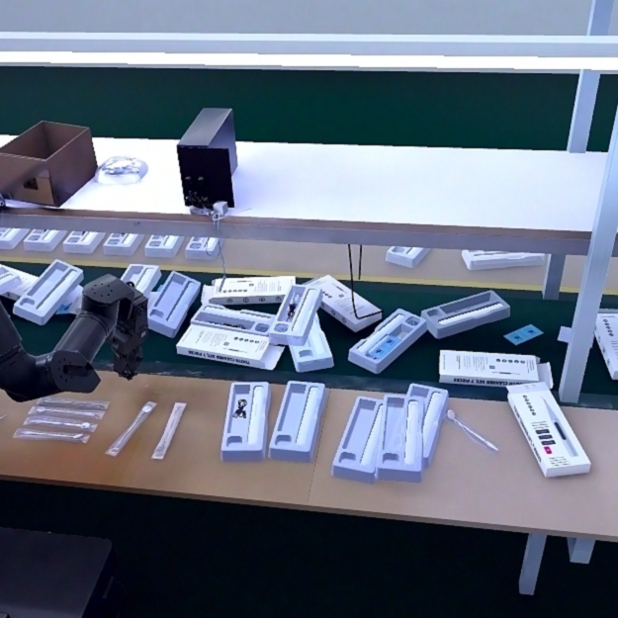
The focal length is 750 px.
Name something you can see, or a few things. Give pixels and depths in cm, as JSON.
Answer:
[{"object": "empty tray", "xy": [29, 305], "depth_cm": 219.4}, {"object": "white box", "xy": [208, 341], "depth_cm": 203.4}, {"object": "plastic tray", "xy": [238, 392], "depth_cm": 188.7}, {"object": "wrapped dental mirror", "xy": [61, 401], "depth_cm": 188.2}]

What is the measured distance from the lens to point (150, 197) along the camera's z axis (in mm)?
1800

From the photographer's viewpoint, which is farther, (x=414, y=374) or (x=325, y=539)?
(x=325, y=539)

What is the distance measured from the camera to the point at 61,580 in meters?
1.882

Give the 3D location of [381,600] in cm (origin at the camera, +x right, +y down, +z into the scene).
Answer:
(21.8, 88.2, 227.8)

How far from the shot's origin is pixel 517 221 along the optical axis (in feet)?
5.377

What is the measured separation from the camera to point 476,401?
1.840 metres

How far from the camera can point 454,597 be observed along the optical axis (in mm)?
2277

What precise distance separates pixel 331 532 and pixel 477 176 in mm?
1292

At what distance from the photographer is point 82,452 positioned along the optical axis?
1749mm

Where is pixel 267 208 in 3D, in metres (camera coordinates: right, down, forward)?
(-0.095, -0.232, 1.733)

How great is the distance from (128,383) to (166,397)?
0.411ft

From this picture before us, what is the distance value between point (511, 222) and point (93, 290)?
35.57 inches

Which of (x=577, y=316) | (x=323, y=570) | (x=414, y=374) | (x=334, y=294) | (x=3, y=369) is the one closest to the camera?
(x=3, y=369)

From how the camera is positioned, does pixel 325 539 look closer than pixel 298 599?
No

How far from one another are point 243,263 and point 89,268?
493mm

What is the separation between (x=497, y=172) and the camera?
6.041 ft

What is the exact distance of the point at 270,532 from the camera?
2.498m
